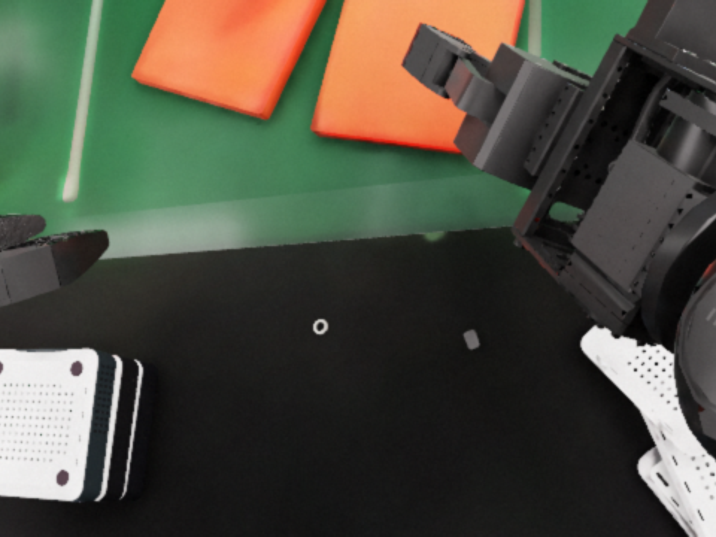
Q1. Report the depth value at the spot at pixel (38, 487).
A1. 0.613 meters

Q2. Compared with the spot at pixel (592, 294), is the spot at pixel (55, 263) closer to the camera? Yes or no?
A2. no

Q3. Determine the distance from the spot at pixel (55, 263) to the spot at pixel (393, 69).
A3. 0.279 meters

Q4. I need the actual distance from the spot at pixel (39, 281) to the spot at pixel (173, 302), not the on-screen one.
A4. 0.181 meters

